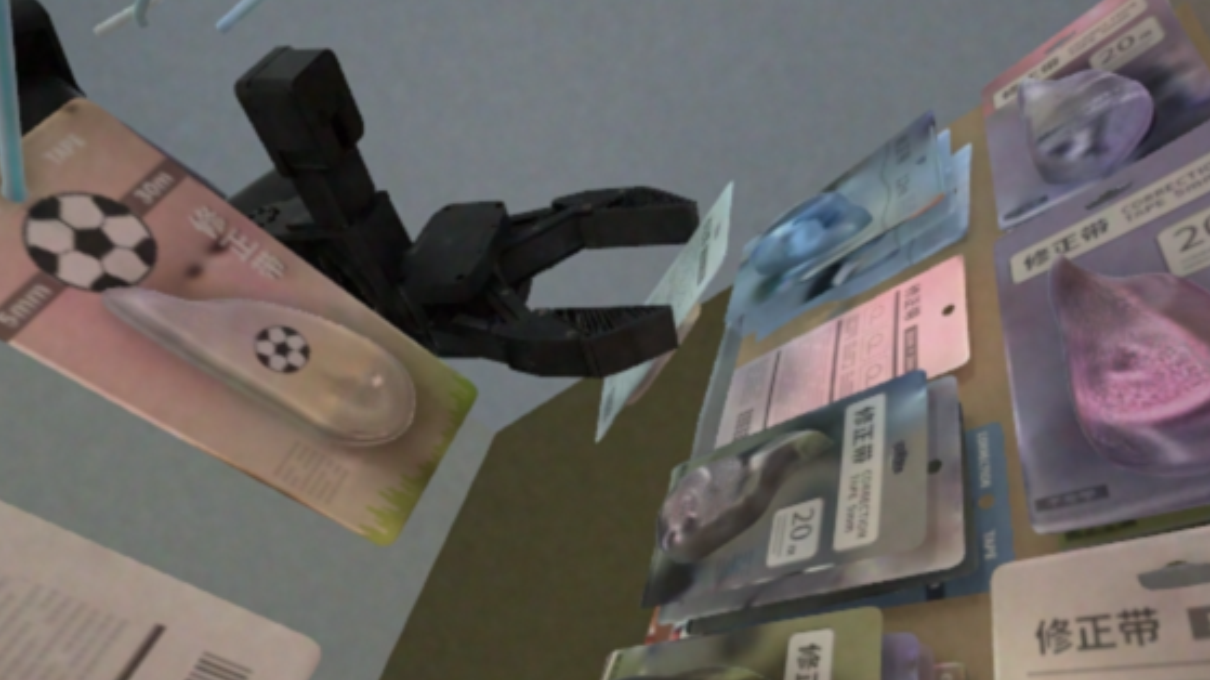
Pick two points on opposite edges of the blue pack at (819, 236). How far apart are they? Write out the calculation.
Real span ≈ 15.9 cm
Opposite edges: (729, 300), (939, 152)
Span in pixels = √((939 − 729)² + (300 − 152)²) = 257 px
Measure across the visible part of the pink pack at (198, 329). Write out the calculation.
Real span ≈ 8.0 cm
Opposite edges: (147, 420), (257, 225)
Span in pixels = √((257 − 147)² + (420 − 225)²) = 224 px
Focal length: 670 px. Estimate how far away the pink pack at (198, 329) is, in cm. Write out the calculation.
Depth = focal length × real span ÷ span in pixels = 670 × 8.0 ÷ 224 = 23.9 cm
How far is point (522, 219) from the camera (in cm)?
42.0
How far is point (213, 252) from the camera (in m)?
0.24
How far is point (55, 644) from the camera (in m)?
0.16
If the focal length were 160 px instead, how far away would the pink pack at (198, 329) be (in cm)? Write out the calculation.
Depth = focal length × real span ÷ span in pixels = 160 × 8.0 ÷ 224 = 5.7 cm
